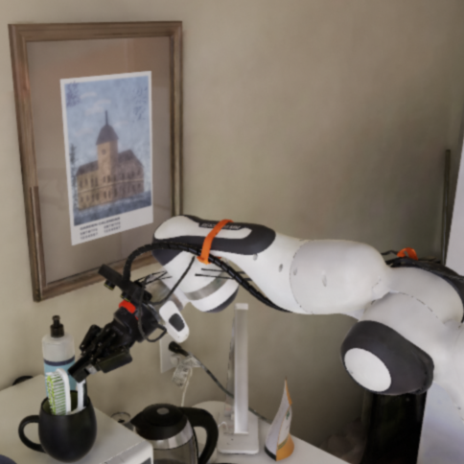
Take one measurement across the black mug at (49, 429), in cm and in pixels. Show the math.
Physical span: about 14.0 cm
Endpoints: (18, 431), (97, 428)
Span in pixels = sqrt((97 - 18)^2 + (431 - 428)^2) = 79 px
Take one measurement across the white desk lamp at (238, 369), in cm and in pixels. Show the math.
Physical span: about 39.8 cm
Endpoints: (238, 303), (238, 454)
Span in pixels = 454 - 303 = 151 px
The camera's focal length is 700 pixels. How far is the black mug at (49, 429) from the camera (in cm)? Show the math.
Distance = focal length * physical span / span in pixels = 700 * 14.0 / 79 = 124.1 cm
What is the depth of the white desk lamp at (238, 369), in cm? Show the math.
Distance = focal length * physical span / span in pixels = 700 * 39.8 / 151 = 184.5 cm
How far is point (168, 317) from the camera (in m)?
1.247
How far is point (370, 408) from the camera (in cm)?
284.6
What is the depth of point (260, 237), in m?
1.034
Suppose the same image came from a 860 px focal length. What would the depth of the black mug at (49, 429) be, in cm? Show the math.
Distance = focal length * physical span / span in pixels = 860 * 14.0 / 79 = 152.4 cm
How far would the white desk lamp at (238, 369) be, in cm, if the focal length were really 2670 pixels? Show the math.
Distance = focal length * physical span / span in pixels = 2670 * 39.8 / 151 = 703.7 cm
